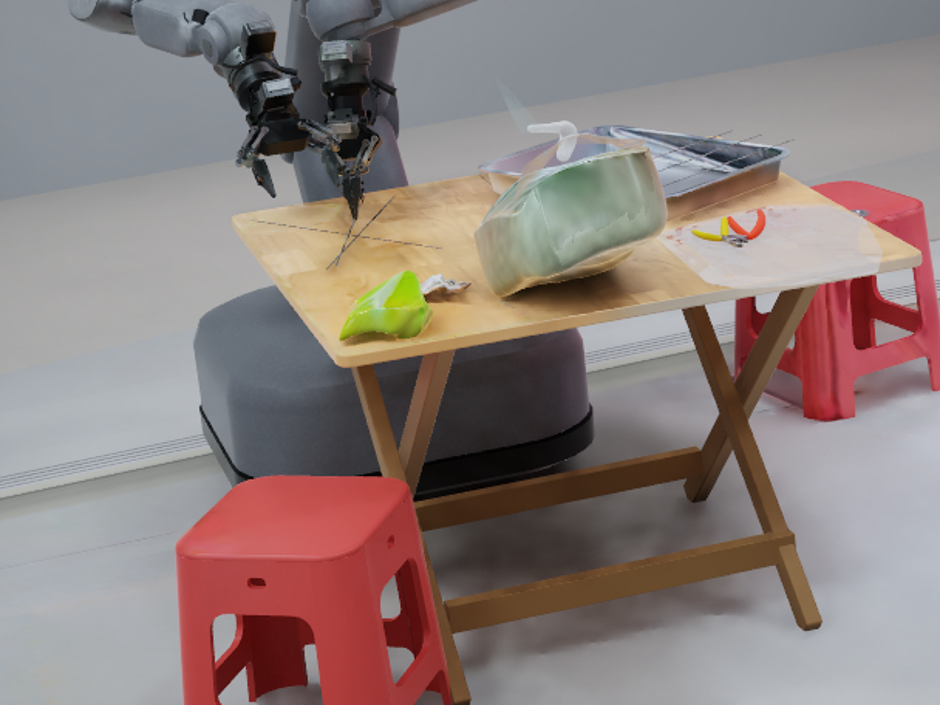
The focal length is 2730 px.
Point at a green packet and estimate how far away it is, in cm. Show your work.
Pixel: (399, 317)
Endpoints: (338, 339), (423, 297)
Span in pixels = √((423 - 338)² + (339 - 297)²) = 95 px
Physical span ≈ 11.7 cm
Distance from the camera = focal length × physical span / span in pixels = 2730 × 11.7 / 95 = 336.2 cm
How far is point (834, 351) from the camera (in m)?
4.505
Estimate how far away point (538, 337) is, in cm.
426.4
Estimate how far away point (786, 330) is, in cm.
369.7
